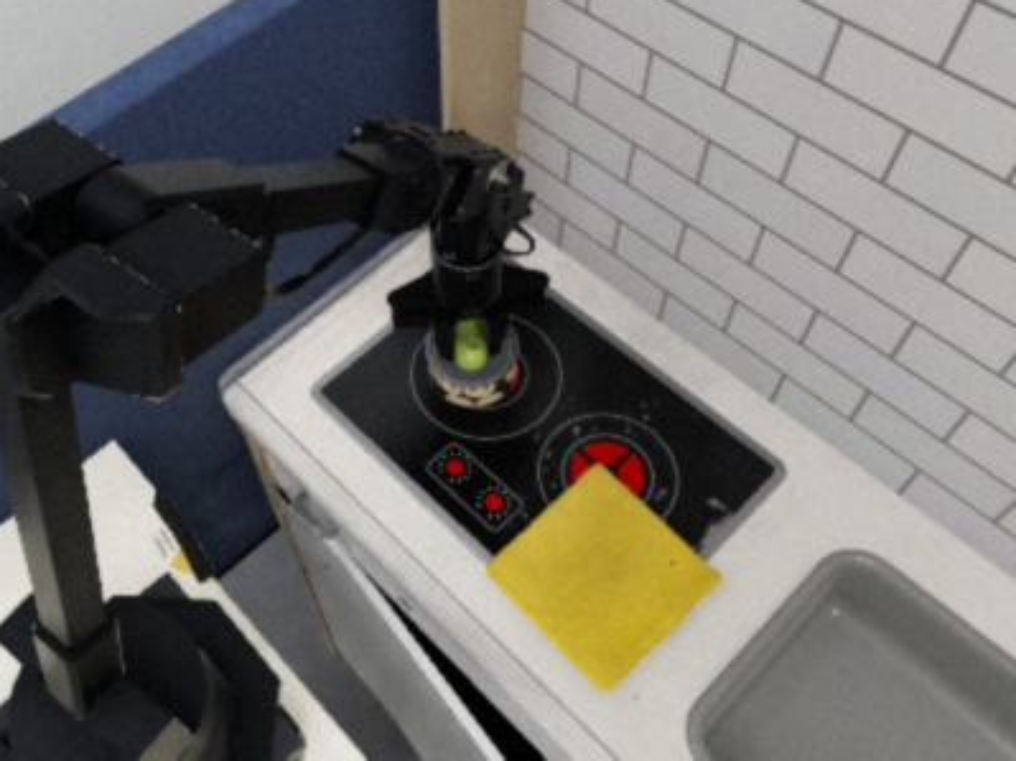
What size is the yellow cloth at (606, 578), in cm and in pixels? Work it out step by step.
Actual span ≈ 10.8 cm
Edge pixels: (542, 514), (664, 636)
Apparent span = sqrt((664 - 542)^2 + (636 - 514)^2) = 173 px
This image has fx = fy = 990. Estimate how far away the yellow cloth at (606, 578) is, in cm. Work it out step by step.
Depth = focal length * actual span / apparent span = 990 * 10.8 / 173 = 61.8 cm
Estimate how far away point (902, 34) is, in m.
0.46
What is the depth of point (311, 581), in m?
1.01
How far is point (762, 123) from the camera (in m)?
0.55
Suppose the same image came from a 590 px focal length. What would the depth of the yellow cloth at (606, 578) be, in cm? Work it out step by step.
Depth = focal length * actual span / apparent span = 590 * 10.8 / 173 = 36.8 cm
